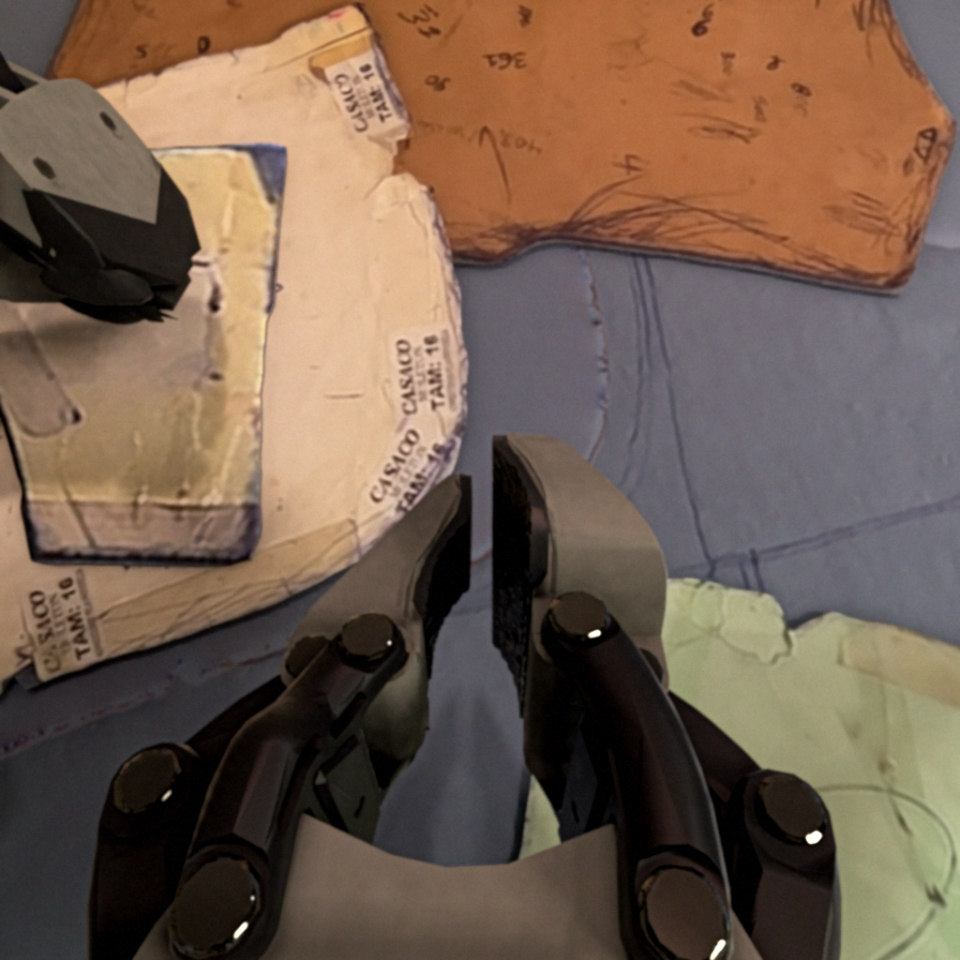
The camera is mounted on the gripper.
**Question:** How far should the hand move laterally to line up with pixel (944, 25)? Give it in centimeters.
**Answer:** Right by 17.9 centimeters.

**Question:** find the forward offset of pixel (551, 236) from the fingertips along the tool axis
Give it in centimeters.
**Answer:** About 12.9 centimeters.

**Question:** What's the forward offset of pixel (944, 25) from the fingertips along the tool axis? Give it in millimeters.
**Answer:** About 209 millimeters.

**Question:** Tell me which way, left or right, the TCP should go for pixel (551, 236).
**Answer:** Right.

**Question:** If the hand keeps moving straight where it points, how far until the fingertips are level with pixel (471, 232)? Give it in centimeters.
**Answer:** About 13.0 centimeters.

